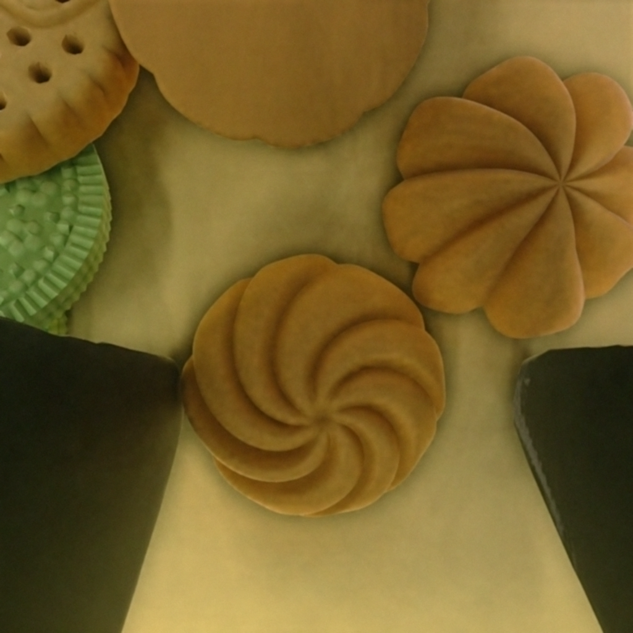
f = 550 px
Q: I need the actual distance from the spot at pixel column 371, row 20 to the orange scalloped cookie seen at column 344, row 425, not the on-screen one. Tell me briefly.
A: Somewhere around 5.5 cm.
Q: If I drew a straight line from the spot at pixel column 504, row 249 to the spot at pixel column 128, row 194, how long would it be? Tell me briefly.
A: Somewhere around 6.0 cm.
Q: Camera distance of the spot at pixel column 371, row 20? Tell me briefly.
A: 7.3 cm from the camera.
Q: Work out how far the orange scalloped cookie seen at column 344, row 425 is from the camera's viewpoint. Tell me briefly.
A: Roughly 7.6 cm from the viewpoint.
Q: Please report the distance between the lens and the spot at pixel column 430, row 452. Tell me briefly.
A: Roughly 9.6 cm from the viewpoint.
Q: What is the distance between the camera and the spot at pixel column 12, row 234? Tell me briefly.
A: Looks like 7.5 cm.
